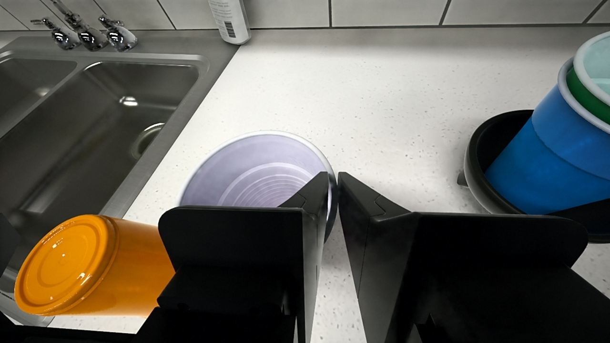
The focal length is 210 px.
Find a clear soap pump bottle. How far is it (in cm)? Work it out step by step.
Location: (238, 33)
Edges: (216, 24), (246, 16)
Size in pixels = sqrt((246 - 216)^2 + (24 - 16)^2) = 31 px
True size ≈ 6.7 cm
Depth = focal length * true size / size in pixels = 210 * 6.7 / 31 = 45.4 cm
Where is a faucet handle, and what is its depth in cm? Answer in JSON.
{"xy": [55, 27], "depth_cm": 52.5}
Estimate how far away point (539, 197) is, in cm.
16.3
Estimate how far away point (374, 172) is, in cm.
25.6
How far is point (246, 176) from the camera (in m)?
0.16
